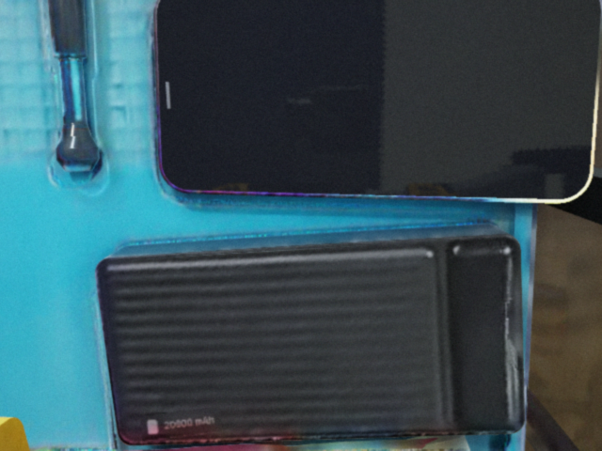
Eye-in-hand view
### how far the spot at pixel <14, 35> from the black power bank at <325, 306>
Give it in inches. Format: JSON
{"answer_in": 5}

### Please give distance of the spot at pixel <229, 218> from the spot at pixel <403, 403>. Give it in inches. Format: JSON
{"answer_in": 3}

### Estimate how far from the lens the black power bank at <325, 306> is. Give it in inches. Format: JSON
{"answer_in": 8}

### Please tell me the depth of the precision screwdriver at <71, 13> as seen from the camera. Give it in inches. Format: JSON
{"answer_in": 8}

### Quick sanity check: the spot at pixel <72, 167> more than 17 in out from the camera? Format: JSON
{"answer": false}

### Camera distance of the spot at pixel <594, 43>, in inches? Format: JSON
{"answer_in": 8}

